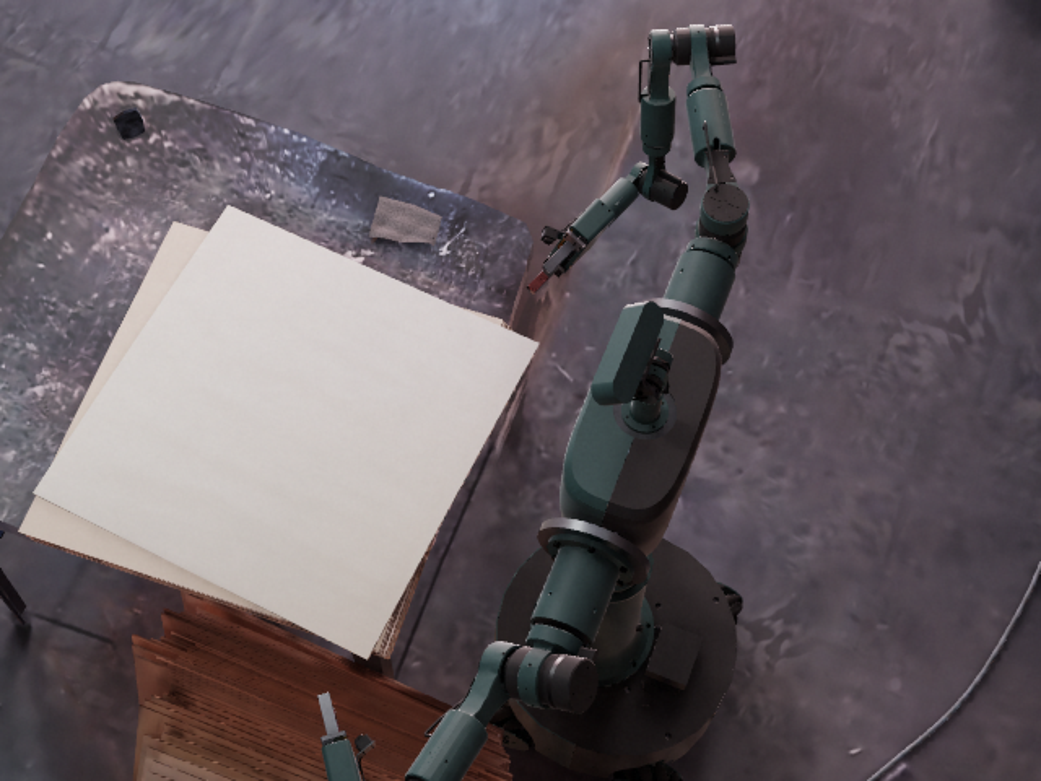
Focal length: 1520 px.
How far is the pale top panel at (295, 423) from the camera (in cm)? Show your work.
Real size ≈ 61.6 cm
Edge pixels: (133, 342), (453, 502)
Size in the image = √((453 − 133)² + (502 − 342)²) = 358 px
Depth = focal length × real size ÷ size in the image = 1520 × 61.6 ÷ 358 = 261.5 cm
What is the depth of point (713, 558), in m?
3.43
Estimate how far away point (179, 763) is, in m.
2.73
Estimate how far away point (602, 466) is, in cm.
211.6
